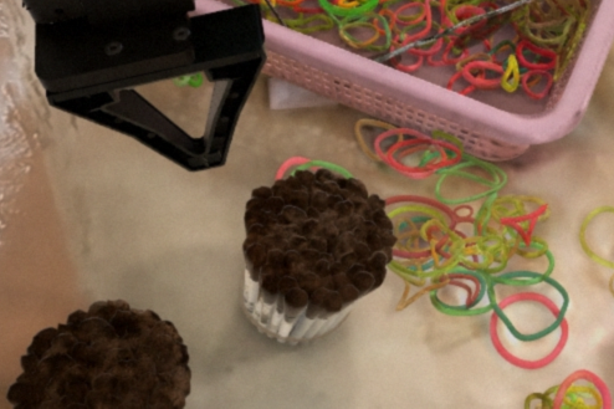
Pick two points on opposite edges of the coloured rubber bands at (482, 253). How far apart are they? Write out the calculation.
Actual size ≈ 7.6 cm
Opposite edges: (396, 256), (550, 251)
Size in pixels = √((550 − 396)² + (256 − 251)²) = 154 px
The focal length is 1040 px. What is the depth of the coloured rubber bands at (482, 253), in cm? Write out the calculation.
Distance = focal length × actual size / size in pixels = 1040 × 7.6 / 154 = 51.3 cm
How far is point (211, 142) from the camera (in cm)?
37.3
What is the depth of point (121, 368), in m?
0.38
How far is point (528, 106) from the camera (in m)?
0.56
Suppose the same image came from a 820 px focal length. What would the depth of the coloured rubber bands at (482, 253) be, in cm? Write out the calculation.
Distance = focal length × actual size / size in pixels = 820 × 7.6 / 154 = 40.5 cm
